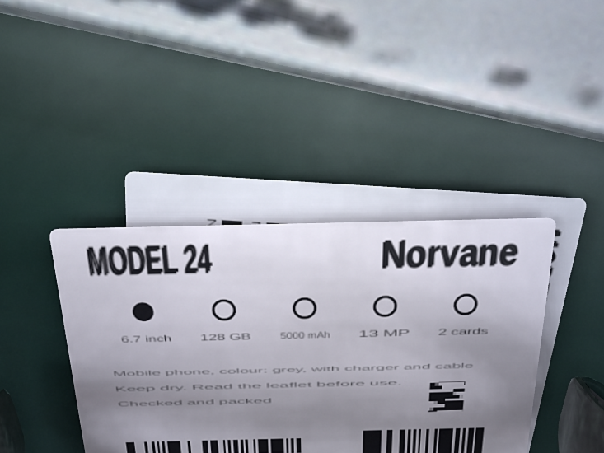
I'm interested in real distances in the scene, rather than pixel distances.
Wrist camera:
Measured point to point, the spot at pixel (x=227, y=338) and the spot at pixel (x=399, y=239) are 0.032m apart.
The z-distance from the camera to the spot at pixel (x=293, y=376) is 0.102m.
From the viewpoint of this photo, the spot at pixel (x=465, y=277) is 0.097m away.
